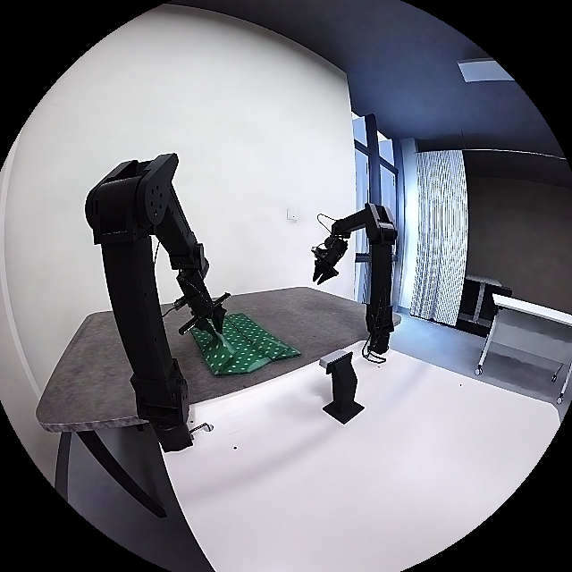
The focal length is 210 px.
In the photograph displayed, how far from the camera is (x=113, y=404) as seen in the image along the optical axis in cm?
29.7

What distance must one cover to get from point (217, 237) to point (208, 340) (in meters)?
0.644

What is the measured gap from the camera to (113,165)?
26.62 inches

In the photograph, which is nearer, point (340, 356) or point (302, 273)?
point (340, 356)

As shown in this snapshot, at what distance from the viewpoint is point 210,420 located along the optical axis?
0.325 metres

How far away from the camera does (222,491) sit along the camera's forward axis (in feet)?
0.605

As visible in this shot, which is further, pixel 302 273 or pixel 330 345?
pixel 302 273

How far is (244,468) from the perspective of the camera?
230 mm

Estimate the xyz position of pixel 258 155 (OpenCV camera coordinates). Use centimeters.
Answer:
(-16.8, -80.7, 113.0)

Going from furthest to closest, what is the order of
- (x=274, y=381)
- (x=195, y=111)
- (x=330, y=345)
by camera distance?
(x=195, y=111) → (x=330, y=345) → (x=274, y=381)

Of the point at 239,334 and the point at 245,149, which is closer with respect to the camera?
the point at 239,334

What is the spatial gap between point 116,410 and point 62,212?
3.227 feet

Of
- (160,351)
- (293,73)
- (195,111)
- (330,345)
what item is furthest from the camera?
(293,73)

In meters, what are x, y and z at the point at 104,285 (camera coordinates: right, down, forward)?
(-0.891, -0.002, 0.771)

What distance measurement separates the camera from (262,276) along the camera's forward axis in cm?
131.3

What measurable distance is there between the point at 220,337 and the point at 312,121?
1.663m

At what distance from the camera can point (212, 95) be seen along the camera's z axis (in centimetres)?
85.1

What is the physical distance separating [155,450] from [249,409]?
1007 millimetres

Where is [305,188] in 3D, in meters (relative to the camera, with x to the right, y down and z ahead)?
(0.135, -0.689, 1.383)

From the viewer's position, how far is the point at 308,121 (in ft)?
4.215

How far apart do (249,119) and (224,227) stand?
2.414ft

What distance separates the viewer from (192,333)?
2.228 ft

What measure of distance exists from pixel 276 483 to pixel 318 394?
232mm
